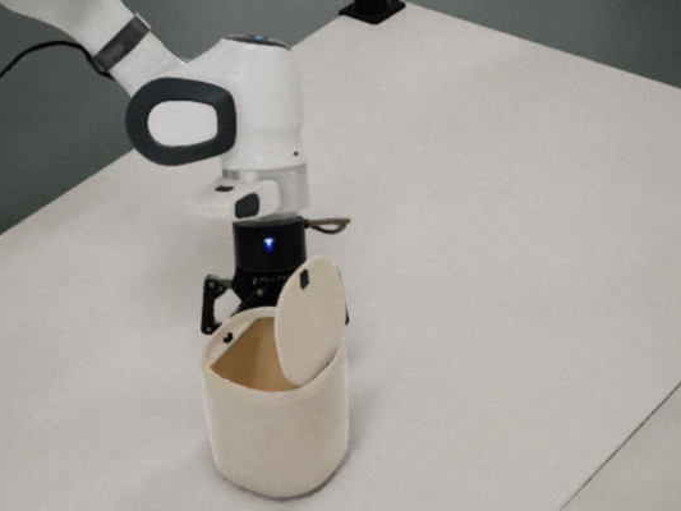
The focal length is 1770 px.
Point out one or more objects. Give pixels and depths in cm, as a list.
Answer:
- cream bin (268,357): 180.8 cm

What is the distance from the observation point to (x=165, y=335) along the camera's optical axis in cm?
196.6

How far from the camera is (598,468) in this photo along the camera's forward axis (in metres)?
1.76

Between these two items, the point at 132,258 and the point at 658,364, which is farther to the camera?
the point at 132,258

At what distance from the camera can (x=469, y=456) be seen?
1.78m

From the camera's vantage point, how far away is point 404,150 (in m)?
2.26

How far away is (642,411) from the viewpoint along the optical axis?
71.95 inches

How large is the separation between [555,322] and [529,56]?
595 millimetres

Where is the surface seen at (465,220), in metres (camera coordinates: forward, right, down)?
(2.123, 0.150, -0.042)

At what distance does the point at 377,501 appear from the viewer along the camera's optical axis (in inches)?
68.36

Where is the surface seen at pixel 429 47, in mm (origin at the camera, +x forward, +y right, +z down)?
(2471, 125, -289)

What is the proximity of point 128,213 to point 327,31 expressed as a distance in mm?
508

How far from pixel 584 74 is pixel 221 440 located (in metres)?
0.90

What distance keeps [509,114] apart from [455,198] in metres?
0.21

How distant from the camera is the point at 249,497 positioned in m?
1.75

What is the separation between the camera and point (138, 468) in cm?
179.0

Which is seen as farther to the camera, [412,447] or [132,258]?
[132,258]

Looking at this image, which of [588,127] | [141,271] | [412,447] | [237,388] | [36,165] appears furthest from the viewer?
[36,165]
